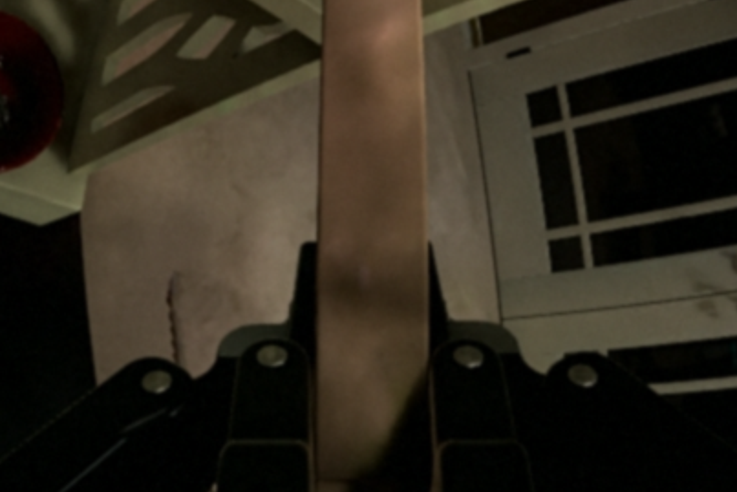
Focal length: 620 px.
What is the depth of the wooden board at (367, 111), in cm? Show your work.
Actual size ≈ 1.9 cm
Opposite edges: (320, 111), (424, 111)
Size in the image = 424 − 320 = 104 px
Distance = focal length × actual size ÷ size in the image = 620 × 1.9 ÷ 104 = 11.3 cm
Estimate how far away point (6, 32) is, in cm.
42.4
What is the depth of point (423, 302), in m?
0.10
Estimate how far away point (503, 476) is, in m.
0.07
